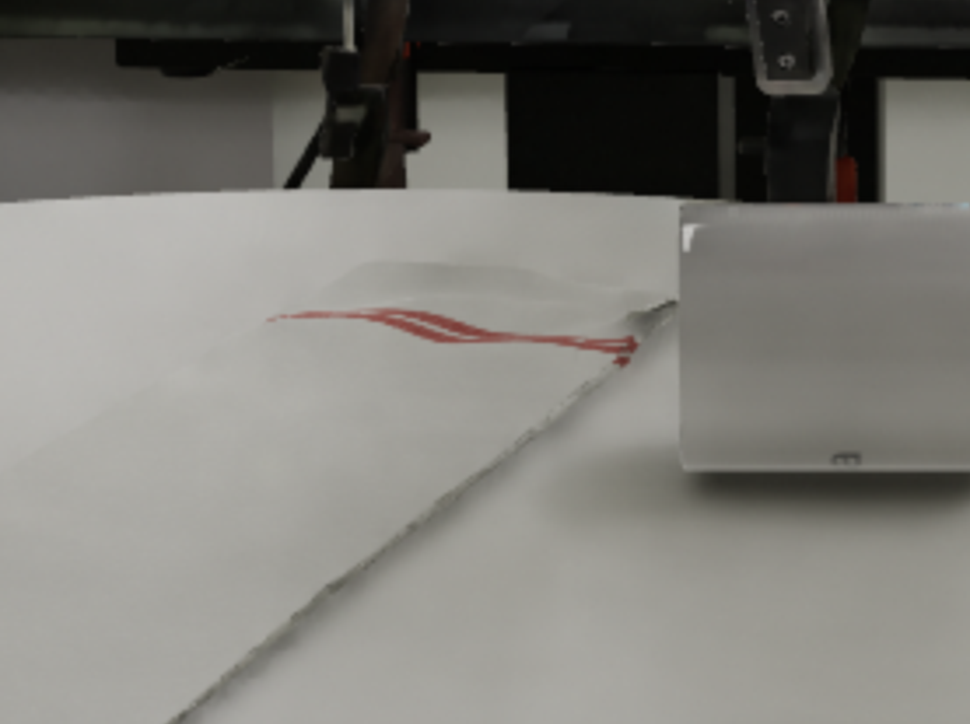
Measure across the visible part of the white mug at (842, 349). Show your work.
Physical size ≈ 8.0 cm
Edges: (842, 202), (842, 467)
Size in the image = 467 − 202 = 265 px
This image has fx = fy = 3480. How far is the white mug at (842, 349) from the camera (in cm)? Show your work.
Depth = focal length × physical size / size in the image = 3480 × 8.0 / 265 = 105.1 cm
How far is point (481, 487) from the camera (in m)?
1.063
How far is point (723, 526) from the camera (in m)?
1.019
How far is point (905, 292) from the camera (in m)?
1.032
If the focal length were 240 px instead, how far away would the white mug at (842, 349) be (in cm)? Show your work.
Depth = focal length × physical size / size in the image = 240 × 8.0 / 265 = 7.2 cm
